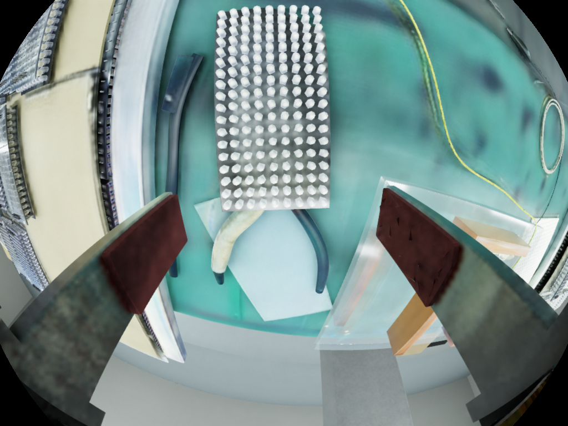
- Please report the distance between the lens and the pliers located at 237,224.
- 0.142 metres
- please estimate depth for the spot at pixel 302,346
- 1.499 metres
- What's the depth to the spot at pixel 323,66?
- 0.099 metres
